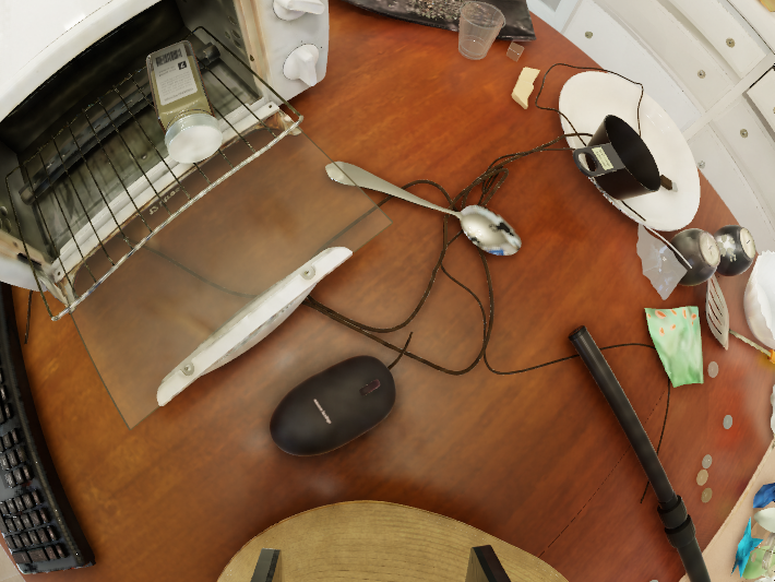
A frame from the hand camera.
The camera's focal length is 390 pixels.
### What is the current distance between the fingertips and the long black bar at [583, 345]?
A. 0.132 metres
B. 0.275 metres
B

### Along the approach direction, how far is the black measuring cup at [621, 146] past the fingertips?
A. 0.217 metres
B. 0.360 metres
A

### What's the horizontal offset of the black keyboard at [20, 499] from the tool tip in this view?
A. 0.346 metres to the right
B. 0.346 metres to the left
B

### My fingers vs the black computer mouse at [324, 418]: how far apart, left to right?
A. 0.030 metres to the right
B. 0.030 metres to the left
B

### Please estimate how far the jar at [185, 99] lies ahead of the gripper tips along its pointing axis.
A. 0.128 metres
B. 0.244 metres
A

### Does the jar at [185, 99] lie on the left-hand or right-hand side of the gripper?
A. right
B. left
B

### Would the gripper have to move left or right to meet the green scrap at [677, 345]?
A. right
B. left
A

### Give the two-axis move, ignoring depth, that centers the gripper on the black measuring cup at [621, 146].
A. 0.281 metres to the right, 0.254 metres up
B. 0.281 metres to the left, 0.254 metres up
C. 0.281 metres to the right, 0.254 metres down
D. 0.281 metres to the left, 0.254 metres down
A

